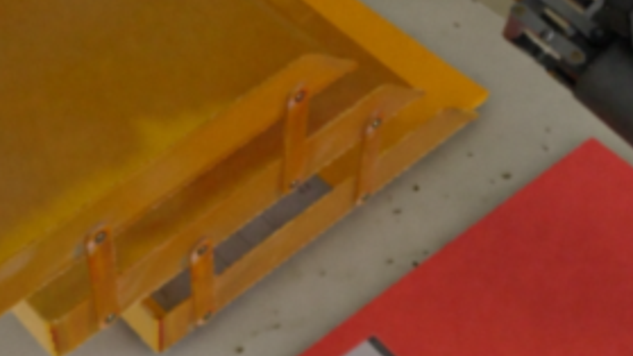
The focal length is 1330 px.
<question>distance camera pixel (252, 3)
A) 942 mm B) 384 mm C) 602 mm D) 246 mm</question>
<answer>A</answer>
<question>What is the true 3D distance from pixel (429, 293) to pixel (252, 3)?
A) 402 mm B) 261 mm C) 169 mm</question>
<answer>B</answer>
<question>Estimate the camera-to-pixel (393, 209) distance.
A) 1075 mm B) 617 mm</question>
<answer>A</answer>
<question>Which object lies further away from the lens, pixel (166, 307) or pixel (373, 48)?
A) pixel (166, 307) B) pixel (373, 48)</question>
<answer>B</answer>
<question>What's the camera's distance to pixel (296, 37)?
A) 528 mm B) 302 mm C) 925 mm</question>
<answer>C</answer>
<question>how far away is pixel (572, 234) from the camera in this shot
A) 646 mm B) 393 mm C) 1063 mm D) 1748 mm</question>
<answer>C</answer>
